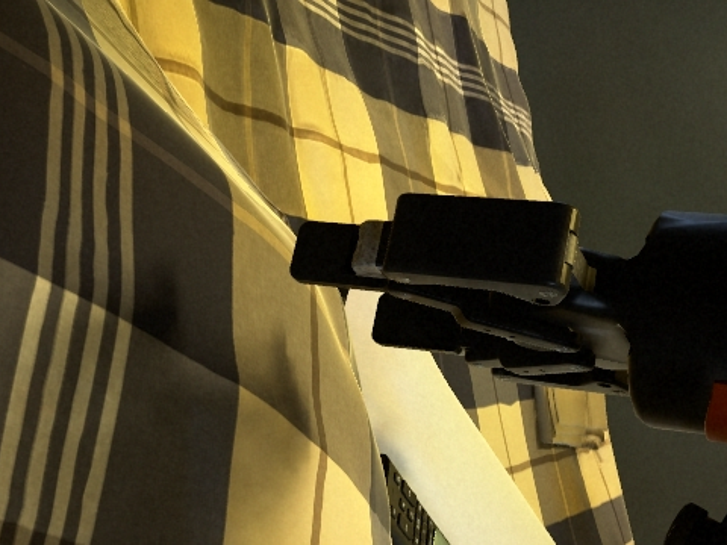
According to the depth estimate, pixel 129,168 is 410 mm from the camera.
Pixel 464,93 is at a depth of 1389 mm.
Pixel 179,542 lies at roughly 389 mm from the camera.
